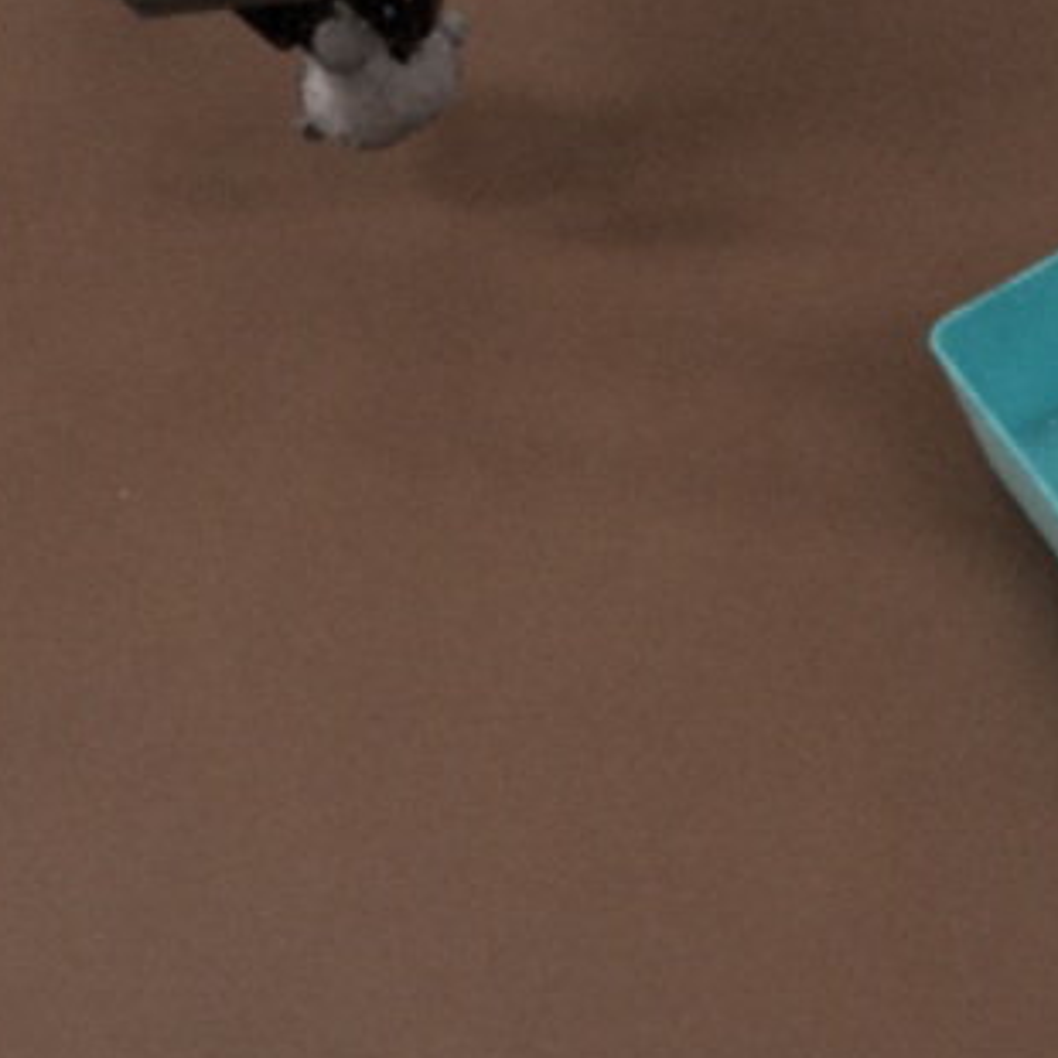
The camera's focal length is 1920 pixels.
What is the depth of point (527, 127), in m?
1.182
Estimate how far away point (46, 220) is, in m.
1.288
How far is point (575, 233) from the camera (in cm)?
111.6
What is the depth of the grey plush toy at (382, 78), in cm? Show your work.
Real size ≈ 9.2 cm
Endpoints: (297, 73), (456, 83)
Apparent size = sqrt((456 - 297)^2 + (83 - 73)^2) = 159 px
Depth = focal length * real size / apparent size = 1920 * 9.2 / 159 = 111.1 cm
